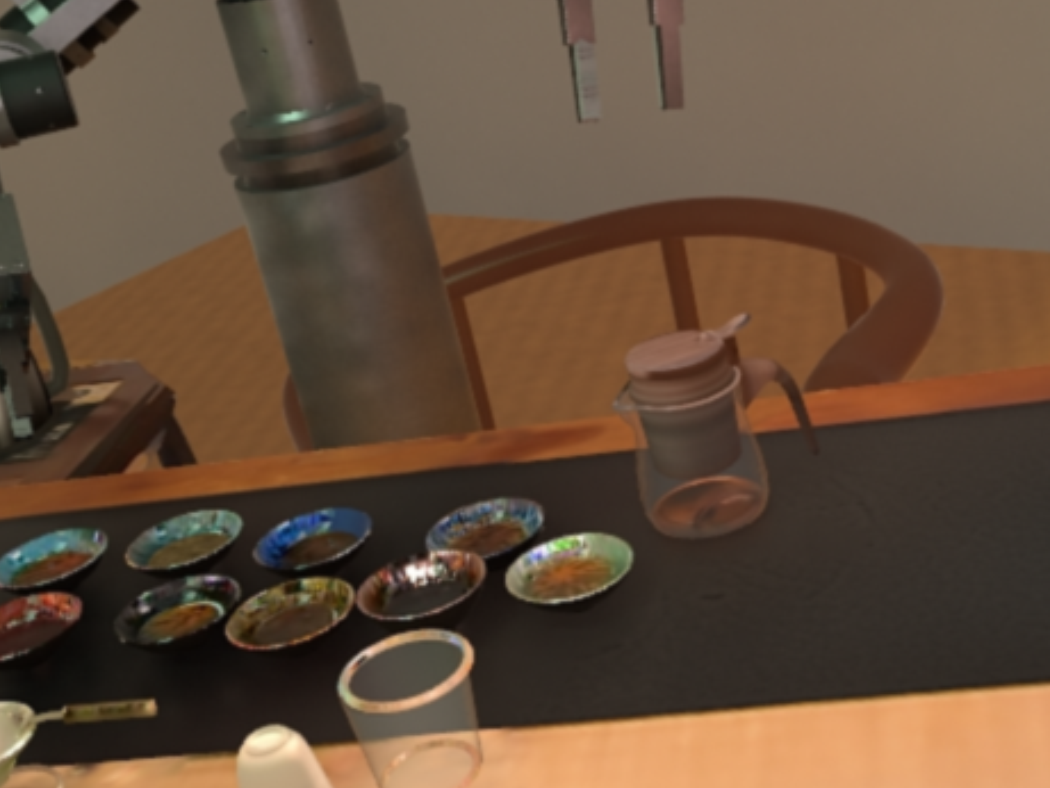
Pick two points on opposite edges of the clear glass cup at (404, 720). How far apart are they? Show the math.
True span ≈ 6.7 cm
Edge pixels: (350, 725), (475, 714)
Span in the image = √((475 - 350)² + (725 - 714)²) = 125 px
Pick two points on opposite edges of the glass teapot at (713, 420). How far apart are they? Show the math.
True span ≈ 13.8 cm
Edge pixels: (686, 330), (745, 523)
Span in the image = √((745 - 686)² + (523 - 330)²) = 202 px
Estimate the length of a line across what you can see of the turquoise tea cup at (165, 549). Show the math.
True span ≈ 8.6 cm
Edge pixels: (125, 558), (239, 535)
Span in the image = √((239 - 125)² + (558 - 535)²) = 116 px
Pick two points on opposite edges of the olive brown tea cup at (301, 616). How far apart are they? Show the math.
True span ≈ 8.2 cm
Edge pixels: (232, 640), (355, 599)
Span in the image = √((355 - 232)² + (640 - 599)²) = 130 px
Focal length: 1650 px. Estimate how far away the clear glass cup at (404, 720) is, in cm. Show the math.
Distance = focal length · true span / span in the image = 1650 · 6.7 / 125 = 88.4 cm
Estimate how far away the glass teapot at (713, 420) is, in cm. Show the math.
Distance = focal length · true span / span in the image = 1650 · 13.8 / 202 = 112.7 cm
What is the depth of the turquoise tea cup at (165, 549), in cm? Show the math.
Distance = focal length · true span / span in the image = 1650 · 8.6 / 116 = 122.3 cm
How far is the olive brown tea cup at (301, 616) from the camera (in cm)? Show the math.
Distance = focal length · true span / span in the image = 1650 · 8.2 / 130 = 104.1 cm
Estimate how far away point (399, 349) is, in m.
1.48
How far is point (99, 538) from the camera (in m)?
1.25
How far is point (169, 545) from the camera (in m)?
1.24
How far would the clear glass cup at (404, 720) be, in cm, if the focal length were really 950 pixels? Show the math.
Distance = focal length · true span / span in the image = 950 · 6.7 / 125 = 50.9 cm
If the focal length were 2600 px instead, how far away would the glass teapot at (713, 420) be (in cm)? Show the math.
Distance = focal length · true span / span in the image = 2600 · 13.8 / 202 = 177.6 cm
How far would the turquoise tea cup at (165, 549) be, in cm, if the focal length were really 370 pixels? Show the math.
Distance = focal length · true span / span in the image = 370 · 8.6 / 116 = 27.4 cm
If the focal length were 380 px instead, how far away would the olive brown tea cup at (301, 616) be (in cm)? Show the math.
Distance = focal length · true span / span in the image = 380 · 8.2 / 130 = 24.0 cm
